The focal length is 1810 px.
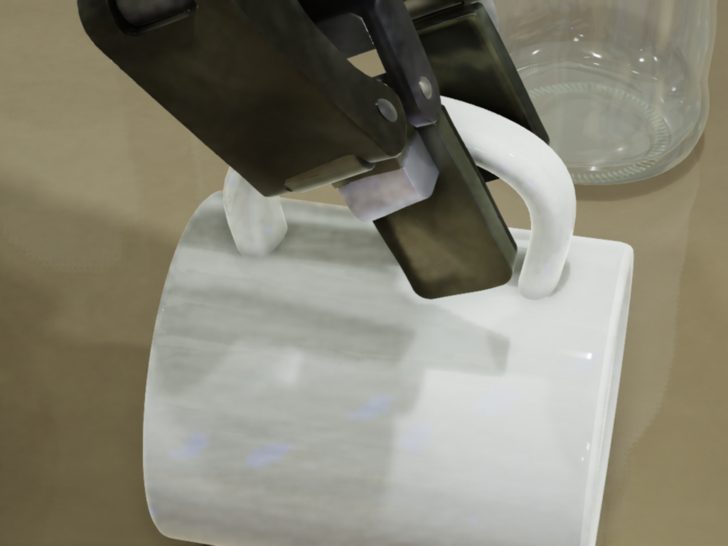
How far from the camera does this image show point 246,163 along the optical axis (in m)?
0.311

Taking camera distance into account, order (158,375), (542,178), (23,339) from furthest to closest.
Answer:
(23,339) > (158,375) > (542,178)

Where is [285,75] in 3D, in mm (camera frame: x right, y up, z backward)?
(-12, 31, -288)

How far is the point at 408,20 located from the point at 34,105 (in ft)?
0.911

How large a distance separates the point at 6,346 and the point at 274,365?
0.445ft

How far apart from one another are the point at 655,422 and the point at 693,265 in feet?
0.219

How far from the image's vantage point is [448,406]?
0.372m

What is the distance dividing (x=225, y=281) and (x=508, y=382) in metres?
0.065

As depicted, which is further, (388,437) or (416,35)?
(388,437)

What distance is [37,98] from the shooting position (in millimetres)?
584

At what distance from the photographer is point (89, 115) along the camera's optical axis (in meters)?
0.576

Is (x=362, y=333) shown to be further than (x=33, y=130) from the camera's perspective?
No

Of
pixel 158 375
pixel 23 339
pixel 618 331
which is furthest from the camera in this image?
pixel 23 339

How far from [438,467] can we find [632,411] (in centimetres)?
10.9

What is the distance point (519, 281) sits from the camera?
38.1 cm

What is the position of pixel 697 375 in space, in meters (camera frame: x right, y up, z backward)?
(0.088, -0.027, -0.480)

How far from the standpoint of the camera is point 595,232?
0.528m

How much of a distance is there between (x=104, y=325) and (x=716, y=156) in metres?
0.196

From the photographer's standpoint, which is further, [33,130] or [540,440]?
[33,130]

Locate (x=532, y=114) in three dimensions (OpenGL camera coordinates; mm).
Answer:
(35, 33, -377)

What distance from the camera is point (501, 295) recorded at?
0.380 m

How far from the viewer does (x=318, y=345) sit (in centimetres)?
37.8

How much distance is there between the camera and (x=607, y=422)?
1.449 ft
